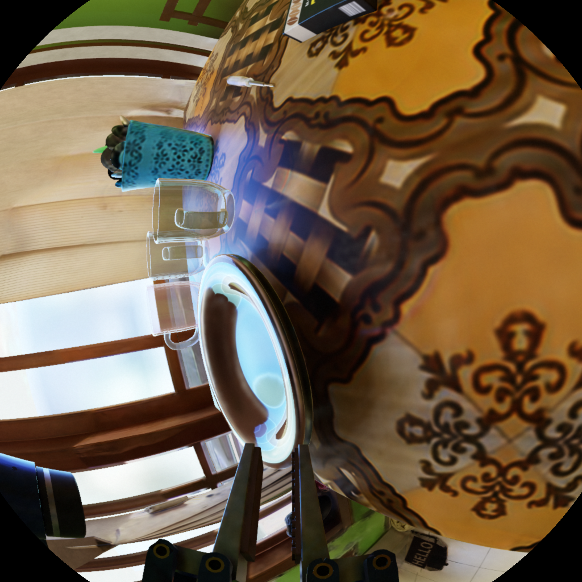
(1) What's the depth to the clear glass mug @ (192, 208)? Reply in plain English.
Solution: Measured from the camera, the clear glass mug @ (192, 208) is 9.1 inches away.
(2) Is the teal container @ (156, 155) at a shallower depth than the spot at pixel (266, 346)? Write 1 for yes and 0 for no.
Solution: 0
(3) If I'm looking through this camera, how far away is the brown plate @ (246, 396)? Reply in plain English.
Solution: Along the camera's viewing axis, the brown plate @ (246, 396) is 10.7 inches out.
(4) How far is the brown plate @ (246, 396) to the teal container @ (156, 155)? Reply in plain English.
Solution: The direct distance between the brown plate @ (246, 396) and the teal container @ (156, 155) works out to 13.3 inches.
(5) Please tell me the depth of the spot at pixel (137, 124) as seen from the camera. Reply in plain English.
Solution: Relative to the camera, the spot at pixel (137, 124) sits at a depth of 9.2 inches.
(6) Compared to the spot at pixel (211, 269), how much farther from the lens is the spot at pixel (213, 337)? Reply in plain English.
Solution: Along the viewing axis, the spot at pixel (213, 337) lies beyond the spot at pixel (211, 269) by 2.3 inches.
